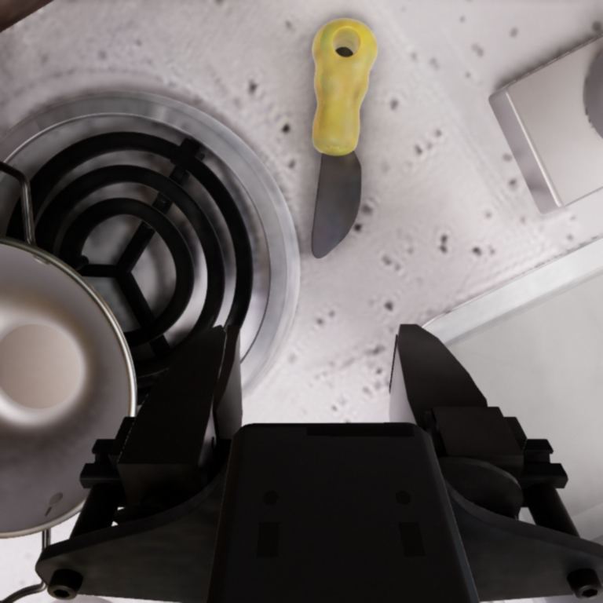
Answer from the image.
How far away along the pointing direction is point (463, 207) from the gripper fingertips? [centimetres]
6.6
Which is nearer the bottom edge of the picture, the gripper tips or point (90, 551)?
point (90, 551)
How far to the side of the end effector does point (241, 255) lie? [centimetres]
left by 2.6
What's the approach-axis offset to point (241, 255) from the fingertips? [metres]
0.044
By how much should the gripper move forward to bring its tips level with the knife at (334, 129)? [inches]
2.5
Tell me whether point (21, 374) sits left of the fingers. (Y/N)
Y
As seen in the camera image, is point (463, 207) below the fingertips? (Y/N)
N
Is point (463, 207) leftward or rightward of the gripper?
right
